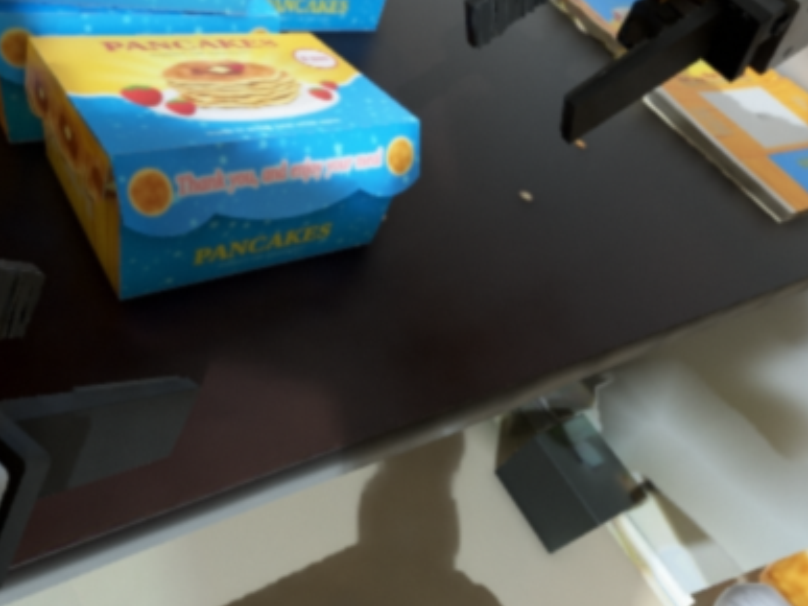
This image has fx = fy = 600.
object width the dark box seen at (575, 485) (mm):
195
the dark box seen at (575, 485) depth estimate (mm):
1001
